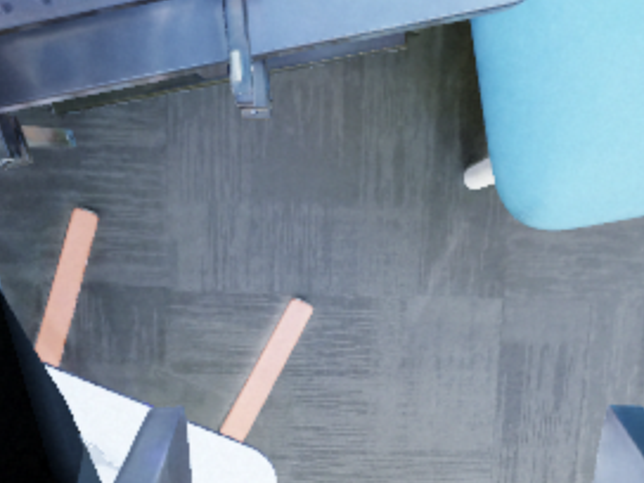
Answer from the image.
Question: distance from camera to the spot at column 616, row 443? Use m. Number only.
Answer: 0.13

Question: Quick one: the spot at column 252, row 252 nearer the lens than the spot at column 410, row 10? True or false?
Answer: false

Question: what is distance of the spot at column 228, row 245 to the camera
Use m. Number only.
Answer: 1.25

